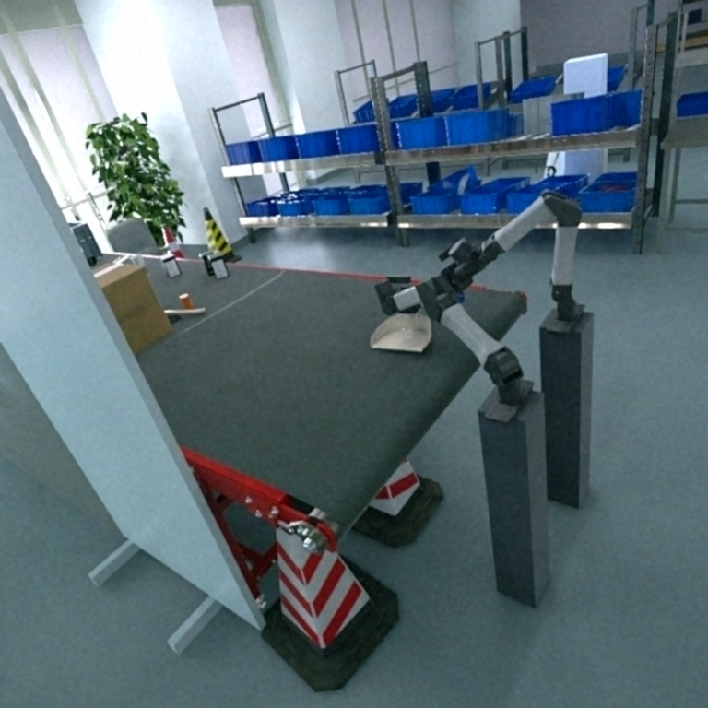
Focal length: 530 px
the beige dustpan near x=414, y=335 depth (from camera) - 1.98 metres
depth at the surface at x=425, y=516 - 2.24 metres
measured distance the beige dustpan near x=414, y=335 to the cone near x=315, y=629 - 1.08 metres
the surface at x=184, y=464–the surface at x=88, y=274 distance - 0.60 metres
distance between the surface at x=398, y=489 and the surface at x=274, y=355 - 0.76 metres
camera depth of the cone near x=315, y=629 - 1.76 metres
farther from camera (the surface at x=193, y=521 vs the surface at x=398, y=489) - the surface at x=398, y=489
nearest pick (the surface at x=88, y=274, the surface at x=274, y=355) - the surface at x=88, y=274
